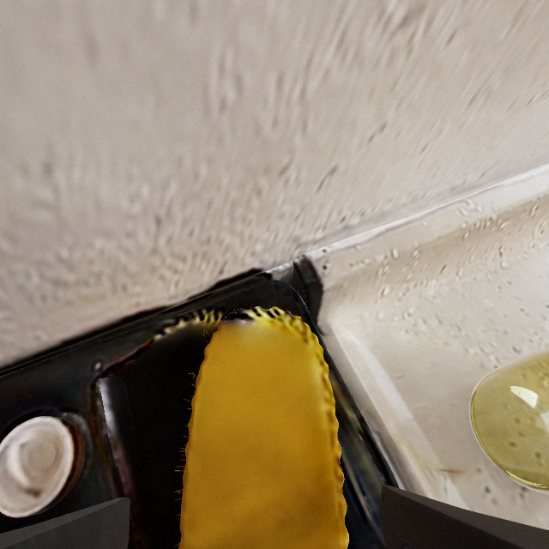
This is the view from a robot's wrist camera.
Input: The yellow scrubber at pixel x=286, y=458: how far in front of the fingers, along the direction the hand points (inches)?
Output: 0.8 inches
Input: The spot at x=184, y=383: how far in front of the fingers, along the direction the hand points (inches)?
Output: 2.9 inches
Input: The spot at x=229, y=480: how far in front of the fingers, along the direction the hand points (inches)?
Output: 0.7 inches
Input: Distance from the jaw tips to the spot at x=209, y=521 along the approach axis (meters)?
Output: 0.012 meters
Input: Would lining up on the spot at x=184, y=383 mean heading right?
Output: nope
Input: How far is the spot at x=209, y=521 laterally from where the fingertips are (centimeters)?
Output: left by 1.6 centimeters
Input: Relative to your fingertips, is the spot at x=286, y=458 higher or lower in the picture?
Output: higher
